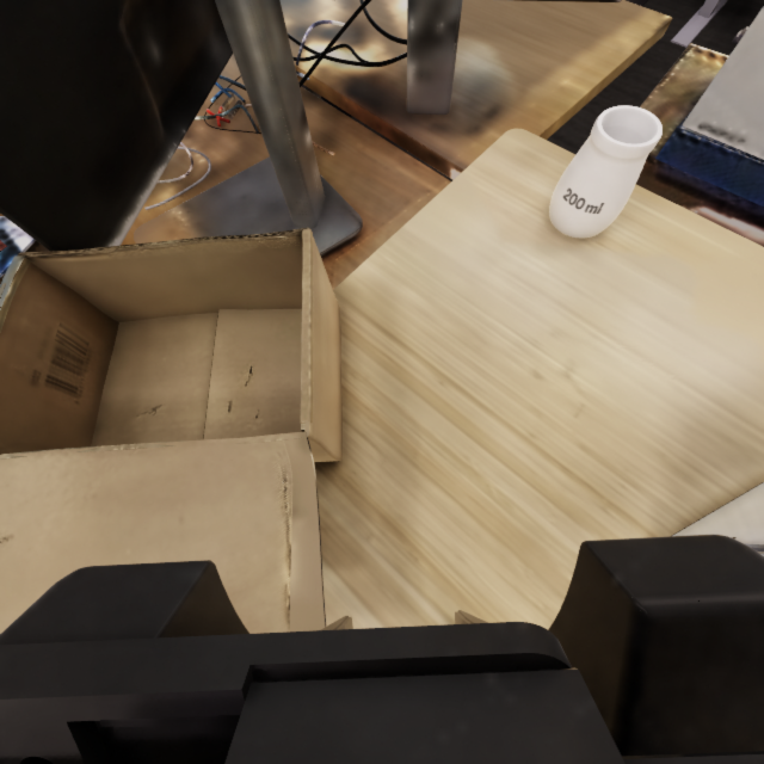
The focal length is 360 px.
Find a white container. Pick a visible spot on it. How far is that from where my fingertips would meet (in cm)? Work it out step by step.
Where the fingertips would meet: at (403, 623), depth ≈ 13.8 cm
White container: at (629, 130), depth ≈ 32.7 cm
Ahead = object depth - fingertip depth = 32.7 - 13.8 = 18.9 cm
Right of the fingertips ≈ 21.5 cm
Down from the fingertips ≈ -31.9 cm
Total distance = sqrt(ahead^2 + right^2 + down^2) = sqrt(18.9^2 + 21.5^2 + (-31.9)^2) = 42.9 cm
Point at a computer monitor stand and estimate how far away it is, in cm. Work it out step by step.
Location: (438, 19)
Edge pixels: (407, 57), (455, 57)
Apparent size = 455 - 407 = 48 px
True size ≈ 6.5 cm
Distance = focal length * true size / apparent size = 360 * 6.5 / 48 = 48.8 cm
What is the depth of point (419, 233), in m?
0.403
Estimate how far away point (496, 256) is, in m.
0.387
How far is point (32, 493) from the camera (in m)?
0.215
